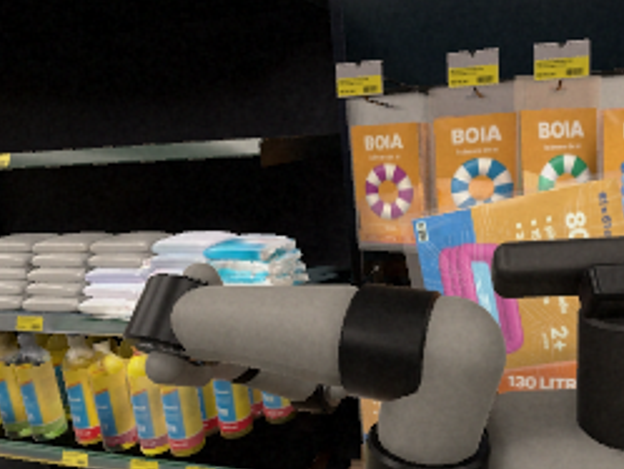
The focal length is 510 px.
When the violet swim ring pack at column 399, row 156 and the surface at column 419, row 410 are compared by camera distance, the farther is the violet swim ring pack at column 399, row 156.
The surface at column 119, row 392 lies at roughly 130.7 cm from the camera.
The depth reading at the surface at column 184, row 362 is 48.9 cm.
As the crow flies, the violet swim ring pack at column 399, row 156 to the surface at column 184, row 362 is 62.1 cm.
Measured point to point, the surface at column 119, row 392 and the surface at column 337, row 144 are 79.4 cm apart.
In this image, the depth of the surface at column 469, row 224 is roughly 67.6 cm.
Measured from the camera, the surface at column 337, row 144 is 129.5 cm away.
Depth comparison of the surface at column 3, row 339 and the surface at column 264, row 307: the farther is the surface at column 3, row 339.
